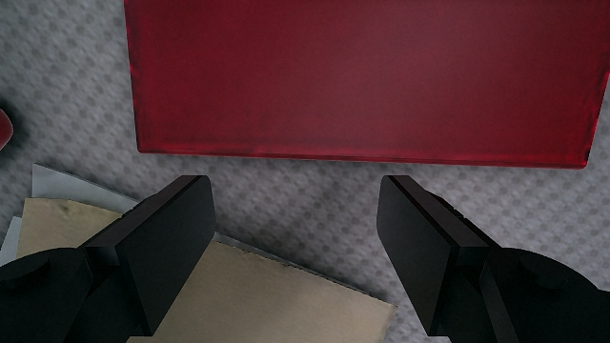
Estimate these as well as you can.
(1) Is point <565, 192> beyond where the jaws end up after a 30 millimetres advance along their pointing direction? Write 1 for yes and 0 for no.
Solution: 1
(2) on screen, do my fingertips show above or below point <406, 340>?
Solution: above
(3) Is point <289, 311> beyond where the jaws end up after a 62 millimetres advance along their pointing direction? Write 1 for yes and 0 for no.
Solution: 0
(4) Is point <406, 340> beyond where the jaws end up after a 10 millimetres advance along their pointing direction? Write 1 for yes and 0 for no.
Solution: 1
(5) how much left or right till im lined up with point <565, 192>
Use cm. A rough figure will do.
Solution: right: 14
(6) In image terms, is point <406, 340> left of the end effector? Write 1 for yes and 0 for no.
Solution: 0
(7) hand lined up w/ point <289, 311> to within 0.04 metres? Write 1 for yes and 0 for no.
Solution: 0
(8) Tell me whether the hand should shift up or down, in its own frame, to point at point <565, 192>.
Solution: down
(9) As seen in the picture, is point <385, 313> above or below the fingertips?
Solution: below
